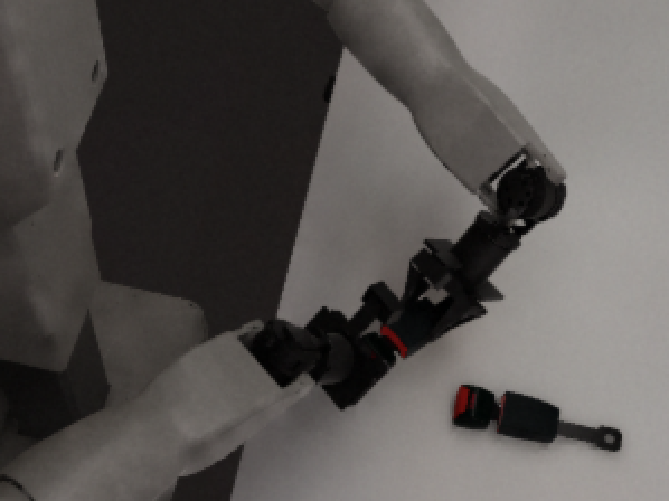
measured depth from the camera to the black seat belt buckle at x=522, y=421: 1.4 metres
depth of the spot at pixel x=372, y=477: 1.4 metres
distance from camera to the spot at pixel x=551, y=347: 1.5 metres
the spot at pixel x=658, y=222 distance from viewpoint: 1.7 metres
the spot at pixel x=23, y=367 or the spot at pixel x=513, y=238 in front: The spot at pixel x=513, y=238
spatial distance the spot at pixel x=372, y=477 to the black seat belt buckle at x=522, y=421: 0.2 metres
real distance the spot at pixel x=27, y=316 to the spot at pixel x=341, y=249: 0.4 metres
